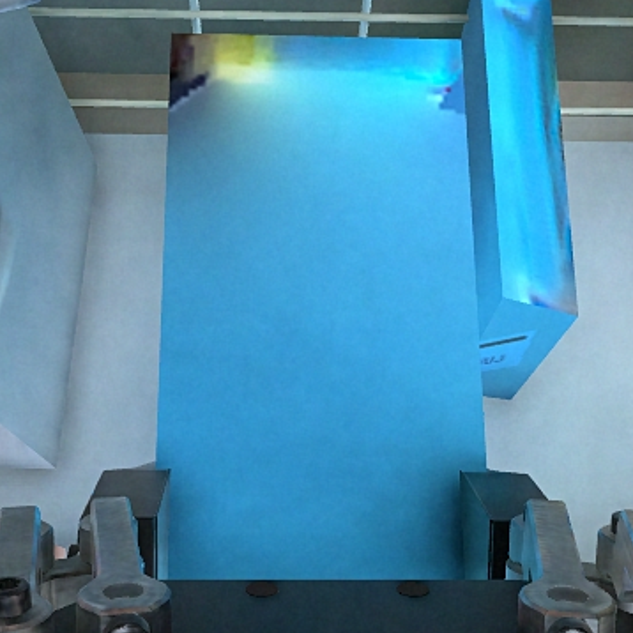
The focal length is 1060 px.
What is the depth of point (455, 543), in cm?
20.0
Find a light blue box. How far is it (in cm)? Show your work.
Pixel: (294, 145)
Endpoints: (160, 306), (477, 306)
Apparent size = 477 - 160 = 317 px
Real size ~ 6.4 cm
Depth = focal length * real size / apparent size = 1060 * 6.4 / 317 = 21.4 cm
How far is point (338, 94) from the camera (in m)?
0.228
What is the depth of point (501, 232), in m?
0.264
